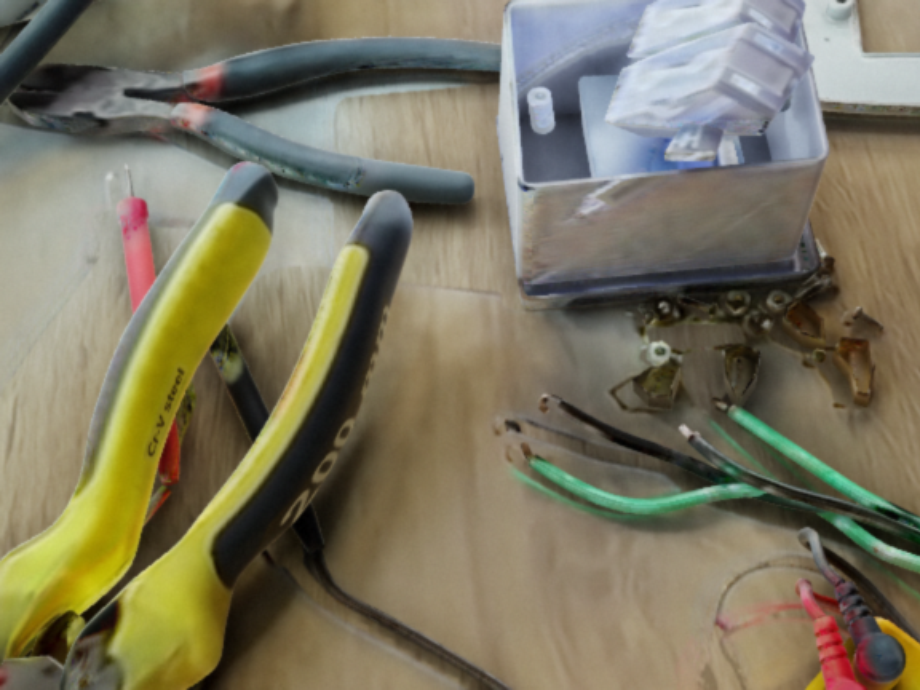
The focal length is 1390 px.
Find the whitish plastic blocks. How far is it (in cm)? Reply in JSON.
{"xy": [740, 77], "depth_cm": 34.3}
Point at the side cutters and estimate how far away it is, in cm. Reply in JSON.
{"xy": [106, 114], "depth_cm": 42.8}
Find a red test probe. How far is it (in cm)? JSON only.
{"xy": [136, 249], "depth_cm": 40.1}
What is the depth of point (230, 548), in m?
0.336
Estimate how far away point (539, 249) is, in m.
0.378
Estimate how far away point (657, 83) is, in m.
0.350
